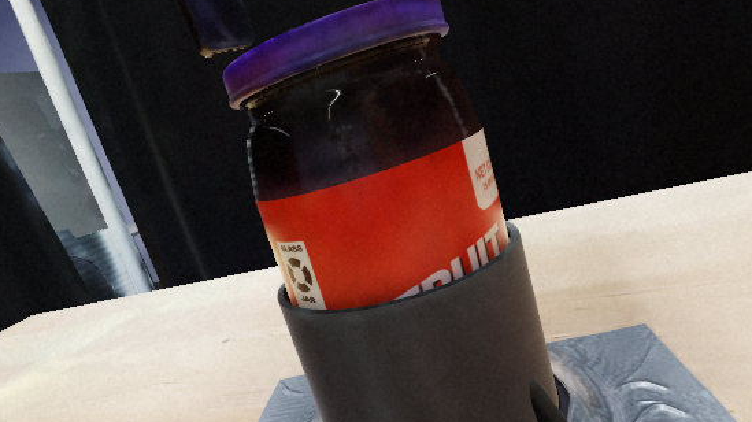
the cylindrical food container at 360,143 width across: 63 mm
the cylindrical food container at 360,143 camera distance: 108 mm
